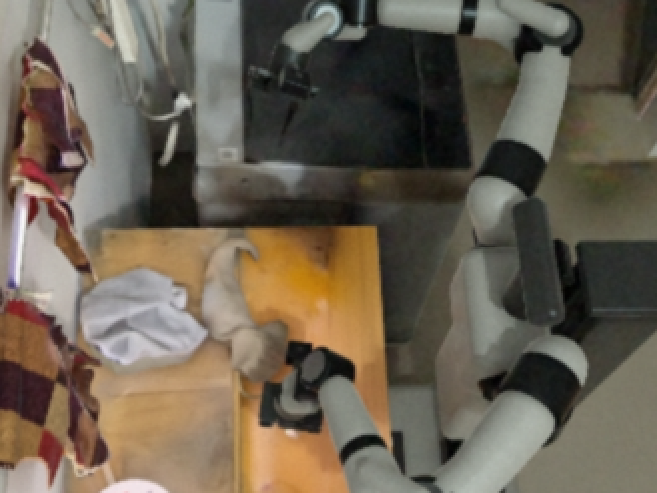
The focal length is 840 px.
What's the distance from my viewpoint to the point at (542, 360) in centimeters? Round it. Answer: 104 cm
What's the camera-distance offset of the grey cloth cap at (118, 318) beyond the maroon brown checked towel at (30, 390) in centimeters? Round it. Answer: 53 cm
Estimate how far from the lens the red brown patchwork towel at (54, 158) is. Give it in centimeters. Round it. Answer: 106 cm
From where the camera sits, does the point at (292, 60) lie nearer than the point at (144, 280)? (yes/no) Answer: Yes
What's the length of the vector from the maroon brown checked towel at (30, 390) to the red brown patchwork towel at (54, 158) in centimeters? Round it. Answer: 31 cm
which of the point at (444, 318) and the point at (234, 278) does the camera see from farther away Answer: The point at (444, 318)
